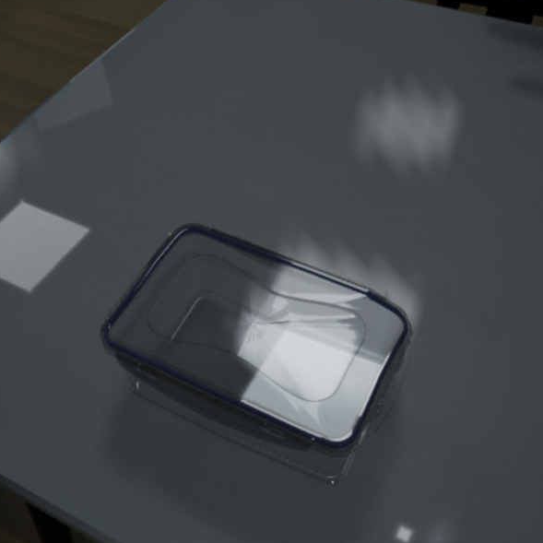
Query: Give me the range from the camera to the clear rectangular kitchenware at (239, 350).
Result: 451 millimeters.
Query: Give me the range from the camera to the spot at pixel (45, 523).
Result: 855 millimeters.
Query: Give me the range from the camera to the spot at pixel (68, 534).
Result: 935 millimeters.
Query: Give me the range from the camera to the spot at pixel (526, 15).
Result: 1757 millimeters.
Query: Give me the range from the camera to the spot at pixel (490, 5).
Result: 963 millimeters.
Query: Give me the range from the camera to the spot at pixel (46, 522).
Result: 853 millimeters.
